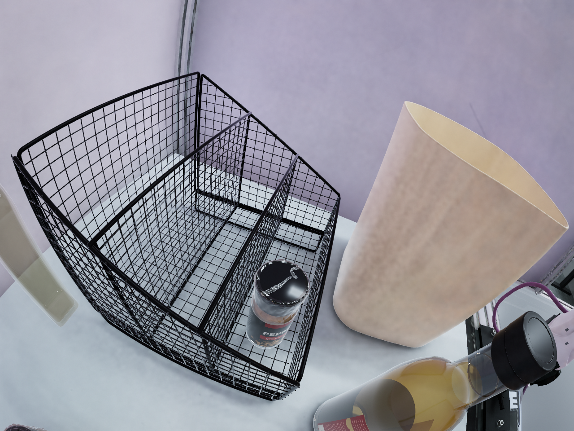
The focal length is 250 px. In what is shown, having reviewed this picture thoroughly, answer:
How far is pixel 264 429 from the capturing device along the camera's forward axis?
200 mm

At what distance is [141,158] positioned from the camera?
0.484 m

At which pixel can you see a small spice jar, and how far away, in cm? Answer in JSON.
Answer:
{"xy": [263, 335], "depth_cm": 21.2}

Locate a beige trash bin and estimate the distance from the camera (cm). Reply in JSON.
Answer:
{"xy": [425, 247], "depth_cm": 19.2}

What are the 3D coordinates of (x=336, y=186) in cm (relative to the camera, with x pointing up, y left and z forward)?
(6.2, -10.6, 53.2)

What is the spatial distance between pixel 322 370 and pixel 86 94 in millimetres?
527

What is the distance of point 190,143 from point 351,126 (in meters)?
0.393

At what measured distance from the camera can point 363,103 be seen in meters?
0.412

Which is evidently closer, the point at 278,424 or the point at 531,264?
the point at 531,264

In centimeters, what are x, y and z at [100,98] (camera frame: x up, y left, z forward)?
(19.8, 31.5, 31.3)

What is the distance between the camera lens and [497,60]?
26.8cm

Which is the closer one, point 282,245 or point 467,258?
point 467,258

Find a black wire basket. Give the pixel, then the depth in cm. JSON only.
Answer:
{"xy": [294, 384], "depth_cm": 15.1}

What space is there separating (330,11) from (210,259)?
454 mm

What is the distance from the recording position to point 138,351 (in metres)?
0.231

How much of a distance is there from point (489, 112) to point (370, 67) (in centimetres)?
23.6

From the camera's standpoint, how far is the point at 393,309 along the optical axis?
0.255 m

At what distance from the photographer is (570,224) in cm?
34.0

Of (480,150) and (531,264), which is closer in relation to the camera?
(531,264)

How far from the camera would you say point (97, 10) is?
0.212m

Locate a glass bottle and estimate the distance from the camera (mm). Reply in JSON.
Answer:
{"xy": [50, 293], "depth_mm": 190}
